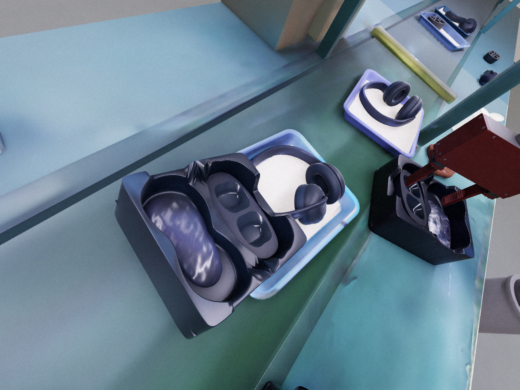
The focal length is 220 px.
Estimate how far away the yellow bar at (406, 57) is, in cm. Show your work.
True size ≈ 48.4 cm
Edges: (373, 28), (454, 100)
Apparent size = sqrt((454 - 373)^2 + (100 - 28)^2) = 108 px
Depth = focal length * true size / apparent size = 220 * 48.4 / 108 = 98.6 cm
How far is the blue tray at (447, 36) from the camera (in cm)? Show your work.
True size ≈ 33.8 cm
Edges: (420, 11), (461, 48)
Apparent size = sqrt((461 - 420)^2 + (48 - 11)^2) = 55 px
Depth = focal length * true size / apparent size = 220 * 33.8 / 55 = 135.2 cm
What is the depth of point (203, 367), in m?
0.321
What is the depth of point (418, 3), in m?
1.597
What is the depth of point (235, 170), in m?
0.395
